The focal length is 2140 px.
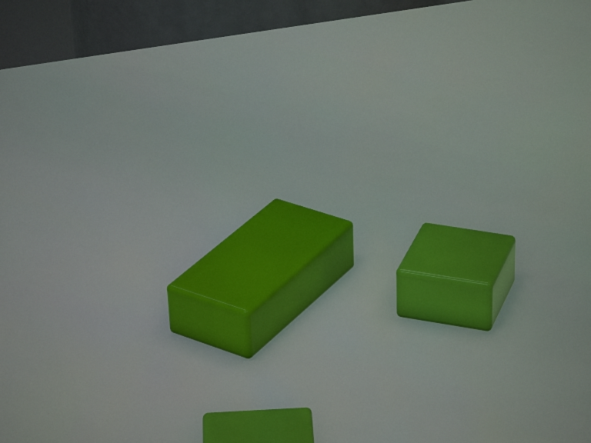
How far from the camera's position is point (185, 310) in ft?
2.024

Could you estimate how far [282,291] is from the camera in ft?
2.025

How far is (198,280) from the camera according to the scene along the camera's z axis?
61.9 centimetres

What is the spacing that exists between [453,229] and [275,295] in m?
0.061

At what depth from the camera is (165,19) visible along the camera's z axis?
93.5 cm

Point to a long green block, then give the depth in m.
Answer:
[281,258], 0.627 m

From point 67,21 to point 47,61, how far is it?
0.099 metres

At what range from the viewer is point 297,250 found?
0.630m

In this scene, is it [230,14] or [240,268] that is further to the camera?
[230,14]

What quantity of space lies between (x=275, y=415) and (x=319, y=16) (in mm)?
395

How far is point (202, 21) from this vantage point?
0.930 m

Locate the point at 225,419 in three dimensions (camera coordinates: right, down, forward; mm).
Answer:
(-18, 52, 561)

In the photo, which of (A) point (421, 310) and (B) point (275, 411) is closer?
(B) point (275, 411)

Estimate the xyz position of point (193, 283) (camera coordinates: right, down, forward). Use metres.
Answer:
(-0.029, 0.018, 0.617)

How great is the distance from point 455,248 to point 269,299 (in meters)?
0.059

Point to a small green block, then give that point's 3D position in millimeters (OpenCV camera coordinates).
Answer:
(473,288), at (51, 19, 613)

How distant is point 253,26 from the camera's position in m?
0.928

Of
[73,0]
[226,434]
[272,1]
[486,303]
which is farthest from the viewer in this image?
[73,0]

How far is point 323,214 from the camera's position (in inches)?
25.47
